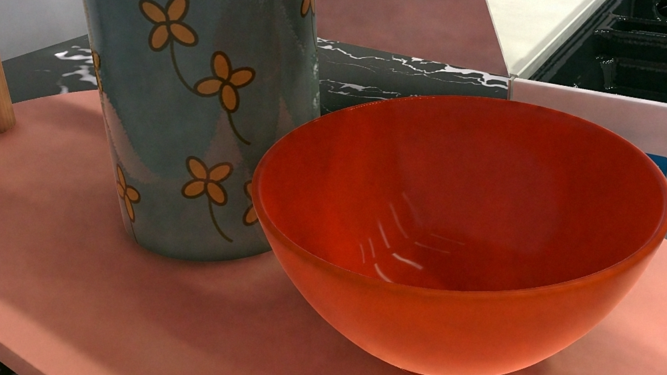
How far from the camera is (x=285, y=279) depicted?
282 mm

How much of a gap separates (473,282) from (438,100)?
0.06 meters

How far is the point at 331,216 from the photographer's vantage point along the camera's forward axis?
262 millimetres

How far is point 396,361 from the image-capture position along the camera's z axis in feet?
0.69

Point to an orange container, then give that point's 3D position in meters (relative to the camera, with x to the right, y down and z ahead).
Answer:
[418,266], at (0.029, 0.026, 0.270)

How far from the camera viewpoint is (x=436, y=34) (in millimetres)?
360

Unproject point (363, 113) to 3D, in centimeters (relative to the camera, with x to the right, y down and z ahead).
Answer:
(1.0, -2.5, 26.8)

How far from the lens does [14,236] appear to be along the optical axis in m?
0.31

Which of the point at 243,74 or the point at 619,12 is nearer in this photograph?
the point at 243,74

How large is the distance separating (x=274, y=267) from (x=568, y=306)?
0.429 ft

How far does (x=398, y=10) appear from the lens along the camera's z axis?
0.36m

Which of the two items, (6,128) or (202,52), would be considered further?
(6,128)

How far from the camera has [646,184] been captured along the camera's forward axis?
225mm

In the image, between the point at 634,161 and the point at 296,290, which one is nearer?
the point at 634,161

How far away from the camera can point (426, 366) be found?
0.20 meters

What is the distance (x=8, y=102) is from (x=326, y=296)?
0.27 metres

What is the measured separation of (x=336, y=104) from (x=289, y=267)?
29.8 centimetres

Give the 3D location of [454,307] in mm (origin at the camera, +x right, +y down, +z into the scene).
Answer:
(27, 26, 178)
